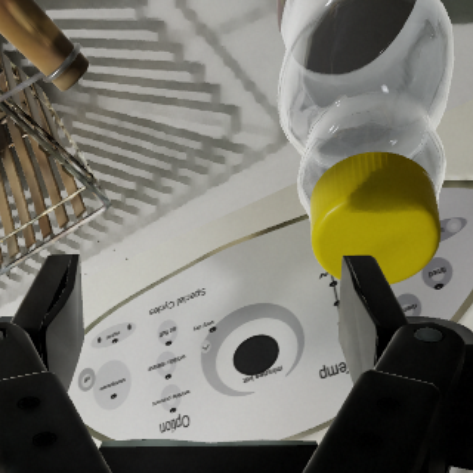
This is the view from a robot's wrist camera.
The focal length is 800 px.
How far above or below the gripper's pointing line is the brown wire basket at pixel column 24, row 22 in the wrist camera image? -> 4.2 centimeters up.
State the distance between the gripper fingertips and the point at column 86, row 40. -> ~32.3 centimeters.
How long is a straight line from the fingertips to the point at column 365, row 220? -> ~6.1 centimeters.
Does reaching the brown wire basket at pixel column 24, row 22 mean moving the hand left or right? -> Left.
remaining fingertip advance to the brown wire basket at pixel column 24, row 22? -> ~16.1 centimeters.
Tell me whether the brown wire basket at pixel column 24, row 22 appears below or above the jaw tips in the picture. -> Above.
